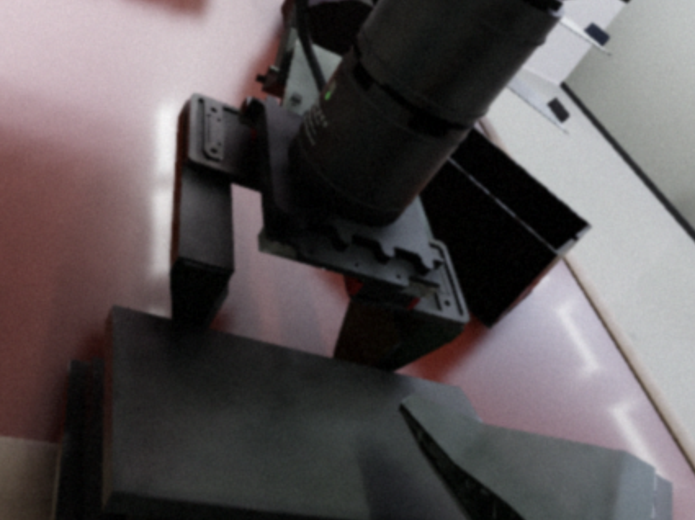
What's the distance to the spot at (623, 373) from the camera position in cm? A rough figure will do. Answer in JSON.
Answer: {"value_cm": 52}
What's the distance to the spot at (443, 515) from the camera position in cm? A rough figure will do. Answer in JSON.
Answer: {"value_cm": 24}
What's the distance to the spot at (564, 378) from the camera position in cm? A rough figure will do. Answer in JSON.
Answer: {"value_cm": 47}
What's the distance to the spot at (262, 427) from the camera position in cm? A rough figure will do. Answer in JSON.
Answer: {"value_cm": 23}
